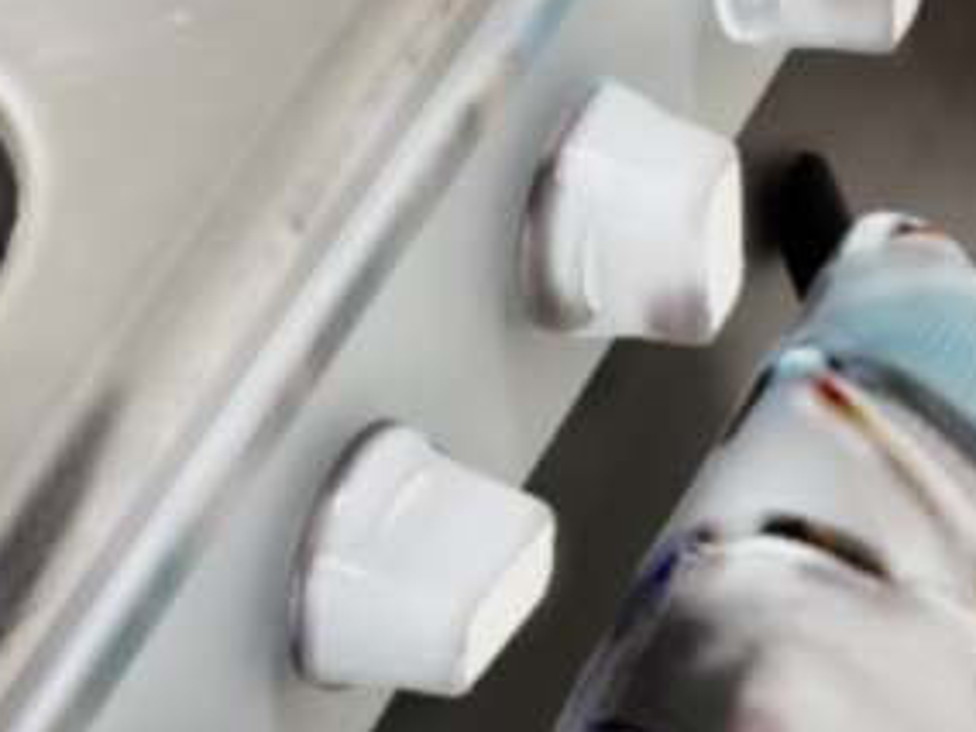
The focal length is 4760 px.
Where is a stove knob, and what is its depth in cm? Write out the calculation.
Location: (386, 585)
Endpoints: (342, 693), (474, 467)
Apparent size = sqrt((474 - 342)**2 + (693 - 467)**2) = 262 px
Real size ~ 3.4 cm
Depth = focal length * real size / apparent size = 4760 * 3.4 / 262 = 61.8 cm
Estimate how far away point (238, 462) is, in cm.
57.7
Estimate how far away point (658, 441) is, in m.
0.753
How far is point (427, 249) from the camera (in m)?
0.616
